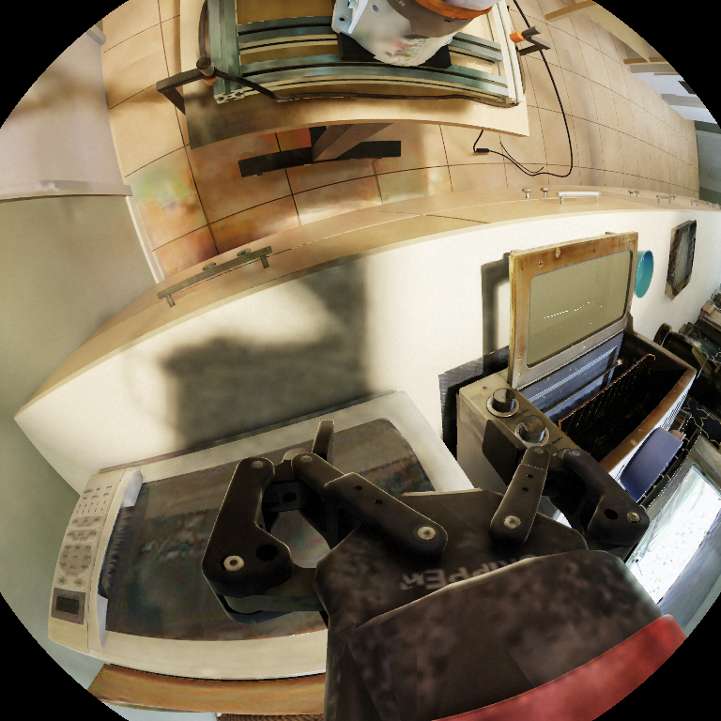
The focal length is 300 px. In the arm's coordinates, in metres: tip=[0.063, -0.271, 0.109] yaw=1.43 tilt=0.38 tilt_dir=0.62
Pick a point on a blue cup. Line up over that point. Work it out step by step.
Blue cup: at (662, 443)
Going straight down, the gripper lands at: (338, 312)
Gap right in the picture ~ 0.347 m
Gap up in the picture ~ -0.075 m
Picture right, in the arm's axes = (cos(yaw), sin(yaw)) = (cos(1.43), sin(1.43)) = (0.140, 0.990)
Picture up, in the arm's axes = (-sin(yaw), cos(yaw)) = (-0.990, 0.140)
Move = gap right * picture right + gap up * picture up = 0.347 * (0.140, 0.990) + (-0.075) * (-0.990, 0.140) = (0.123, 0.333) m
Target = tip + move = (0.063, -0.271) + (0.123, 0.333) = (0.186, 0.062) m
Length of the move = sqrt(0.123**2 + 0.333**2) = 0.355 m
Lined up before the move (within 0.02 m)? 0.355 >= 0.02, so no
